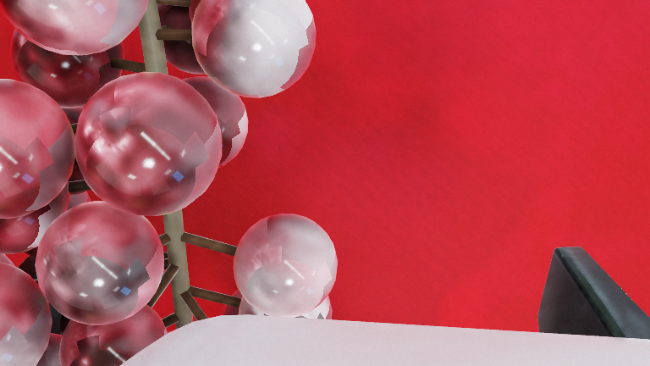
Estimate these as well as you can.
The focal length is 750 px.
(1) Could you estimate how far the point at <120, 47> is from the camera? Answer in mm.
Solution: 118
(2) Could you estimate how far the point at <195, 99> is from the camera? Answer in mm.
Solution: 93
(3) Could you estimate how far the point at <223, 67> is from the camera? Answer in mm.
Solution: 97
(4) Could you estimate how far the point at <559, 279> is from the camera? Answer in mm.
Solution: 149
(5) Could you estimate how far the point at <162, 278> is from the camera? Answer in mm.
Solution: 126
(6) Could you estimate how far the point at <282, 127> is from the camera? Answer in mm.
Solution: 269
